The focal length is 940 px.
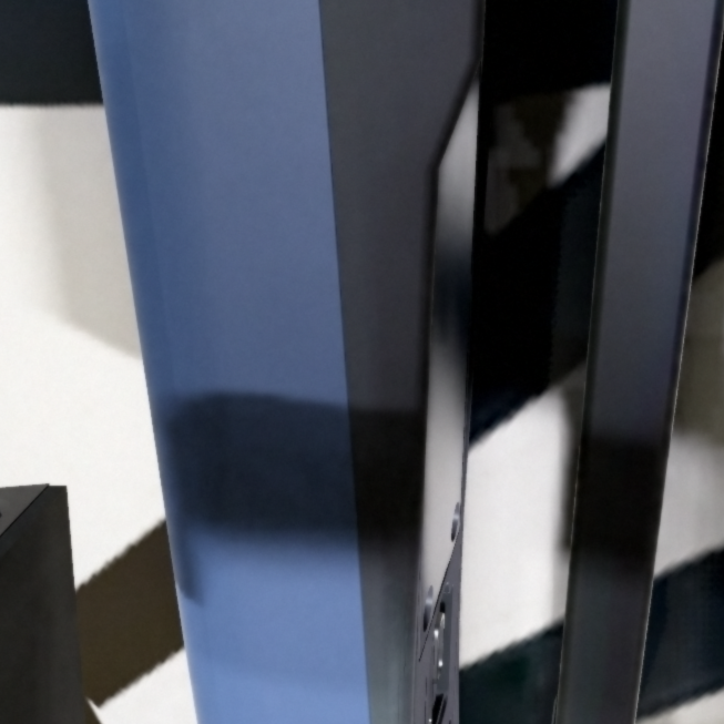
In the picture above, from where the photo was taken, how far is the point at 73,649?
0.066m

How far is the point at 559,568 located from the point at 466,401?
2.8 cm

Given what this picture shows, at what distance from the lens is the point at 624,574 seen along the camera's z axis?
8.5 centimetres

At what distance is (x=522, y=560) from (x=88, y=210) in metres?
0.072

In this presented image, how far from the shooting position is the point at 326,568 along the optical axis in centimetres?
8.8

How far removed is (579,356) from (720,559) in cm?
3.0

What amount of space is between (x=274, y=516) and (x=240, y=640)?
0.049 feet

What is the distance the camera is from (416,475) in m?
0.084

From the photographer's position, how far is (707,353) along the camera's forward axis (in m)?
0.100

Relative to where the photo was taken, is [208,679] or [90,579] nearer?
[208,679]

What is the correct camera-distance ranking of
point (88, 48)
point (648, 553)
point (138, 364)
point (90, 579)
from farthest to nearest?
point (90, 579)
point (138, 364)
point (88, 48)
point (648, 553)

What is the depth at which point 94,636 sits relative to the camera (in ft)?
0.539

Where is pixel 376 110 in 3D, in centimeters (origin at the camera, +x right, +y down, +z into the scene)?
(0.1, -1.9, 6.8)

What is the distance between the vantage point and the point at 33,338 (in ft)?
0.456

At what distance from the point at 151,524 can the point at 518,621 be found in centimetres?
5.6

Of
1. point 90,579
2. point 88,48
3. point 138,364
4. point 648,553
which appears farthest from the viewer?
point 90,579

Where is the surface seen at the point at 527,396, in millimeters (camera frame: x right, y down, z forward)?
(20, 4, 112)

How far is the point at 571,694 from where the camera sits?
93 mm

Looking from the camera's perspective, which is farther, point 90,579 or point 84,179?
point 90,579

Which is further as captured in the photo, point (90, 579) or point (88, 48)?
point (90, 579)

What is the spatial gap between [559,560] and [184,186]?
0.236ft

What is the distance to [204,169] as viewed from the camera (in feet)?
0.239

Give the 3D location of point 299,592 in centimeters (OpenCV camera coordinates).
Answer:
(-0.5, 2.1, 9.0)
